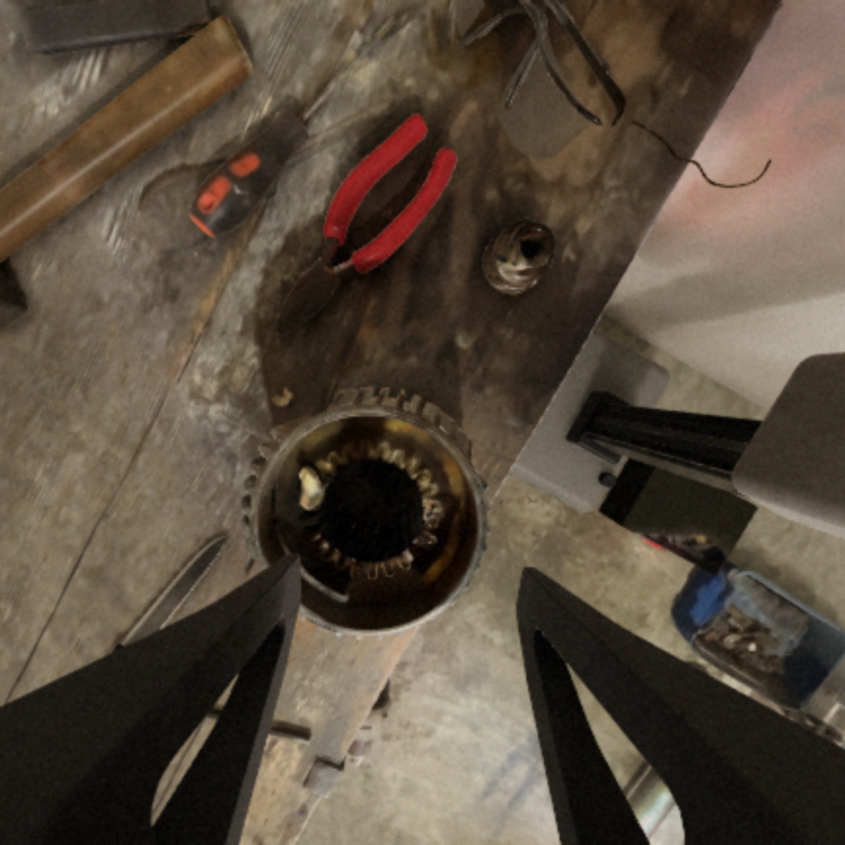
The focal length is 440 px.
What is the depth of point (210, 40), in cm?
30.6
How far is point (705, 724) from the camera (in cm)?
5.1
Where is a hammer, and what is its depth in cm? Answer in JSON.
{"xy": [81, 163], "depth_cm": 31.5}
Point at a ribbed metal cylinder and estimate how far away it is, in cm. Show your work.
Pixel: (409, 581)
Opposite edges: (315, 415), (428, 621)
Span in the image = √((428 - 315)² + (621 - 415)²) = 235 px
True span ≈ 13.2 cm
Depth = focal length · true span / span in the image = 440 · 13.2 / 235 = 24.7 cm
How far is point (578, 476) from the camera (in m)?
1.24
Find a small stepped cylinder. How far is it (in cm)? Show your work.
Pixel: (511, 270)
Opposite edges: (490, 283), (547, 226)
Span in the image = √((547 - 490)² + (283 - 226)²) = 81 px
True span ≈ 5.7 cm
Depth = focal length · true span / span in the image = 440 · 5.7 / 81 = 31.0 cm
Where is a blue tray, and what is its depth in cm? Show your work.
Pixel: (748, 605)
Opposite edges: (731, 676), (786, 590)
Span in the image = √((786 - 731)² + (676 - 590)²) = 102 px
True span ≈ 32.3 cm
Depth = focal length · true span / span in the image = 440 · 32.3 / 102 = 139.3 cm
